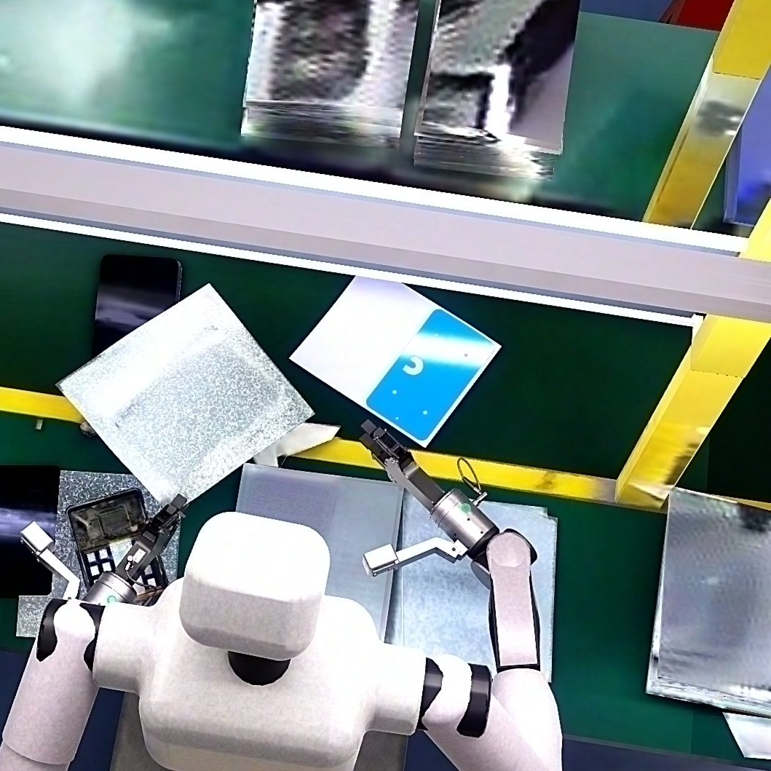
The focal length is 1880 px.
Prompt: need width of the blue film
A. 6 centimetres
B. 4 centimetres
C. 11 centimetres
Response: C. 11 centimetres

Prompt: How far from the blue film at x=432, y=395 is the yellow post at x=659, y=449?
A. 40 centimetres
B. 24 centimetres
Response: A. 40 centimetres

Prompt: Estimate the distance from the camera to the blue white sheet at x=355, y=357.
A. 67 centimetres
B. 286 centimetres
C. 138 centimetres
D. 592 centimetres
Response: B. 286 centimetres

